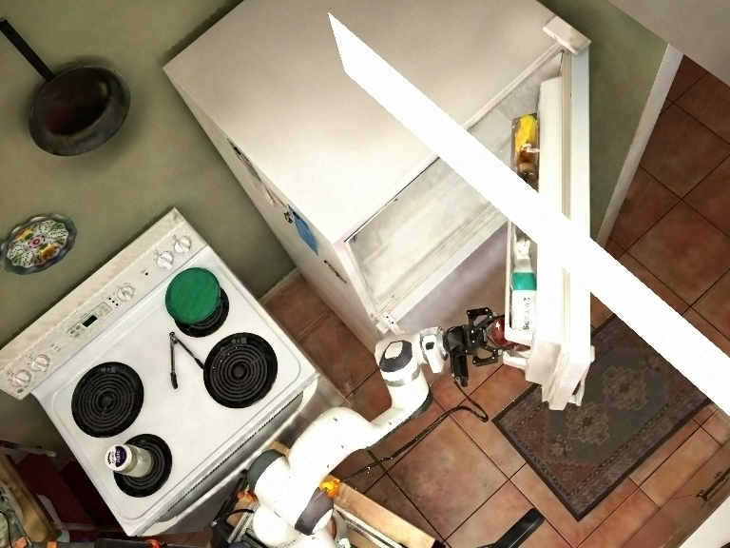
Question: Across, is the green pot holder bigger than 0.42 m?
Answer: no

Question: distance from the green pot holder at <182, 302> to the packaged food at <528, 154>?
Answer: 1.27 m

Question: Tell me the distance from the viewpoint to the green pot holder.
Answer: 2.43 m

